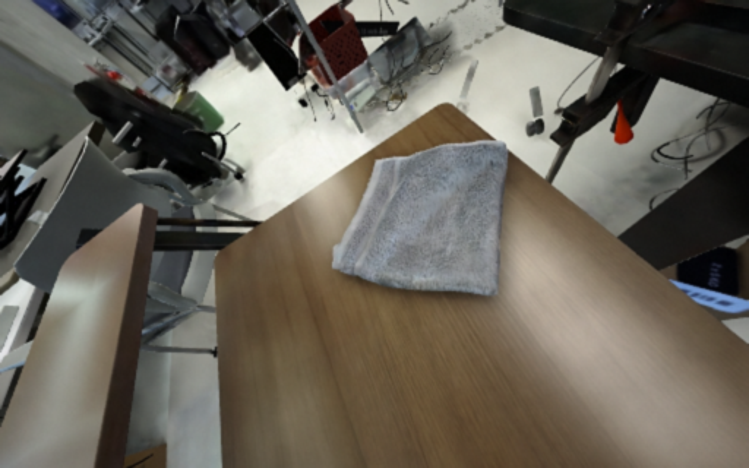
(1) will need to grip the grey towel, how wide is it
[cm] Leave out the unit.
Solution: 16.2
